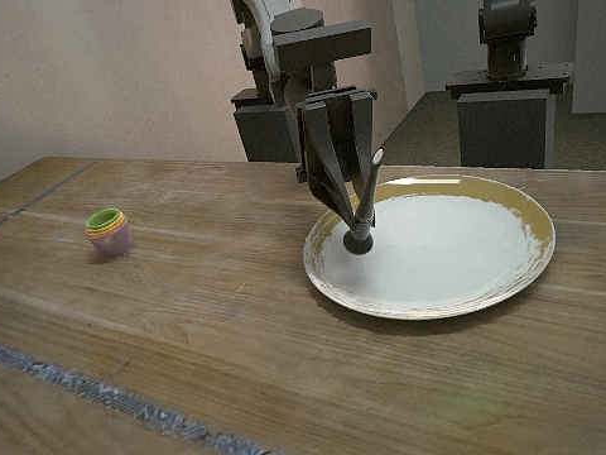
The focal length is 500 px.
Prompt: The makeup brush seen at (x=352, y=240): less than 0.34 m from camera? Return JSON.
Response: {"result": false}

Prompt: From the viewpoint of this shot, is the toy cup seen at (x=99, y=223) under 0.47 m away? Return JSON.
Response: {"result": false}

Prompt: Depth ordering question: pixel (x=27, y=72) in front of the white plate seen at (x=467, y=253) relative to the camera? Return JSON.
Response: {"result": false}

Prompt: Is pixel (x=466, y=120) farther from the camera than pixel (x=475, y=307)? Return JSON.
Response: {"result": true}

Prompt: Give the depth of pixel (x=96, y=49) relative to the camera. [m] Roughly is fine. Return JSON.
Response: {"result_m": 1.29}

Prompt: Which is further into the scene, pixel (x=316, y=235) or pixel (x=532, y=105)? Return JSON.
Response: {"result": "pixel (x=532, y=105)"}

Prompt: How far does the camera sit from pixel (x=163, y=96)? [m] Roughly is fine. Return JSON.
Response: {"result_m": 1.49}

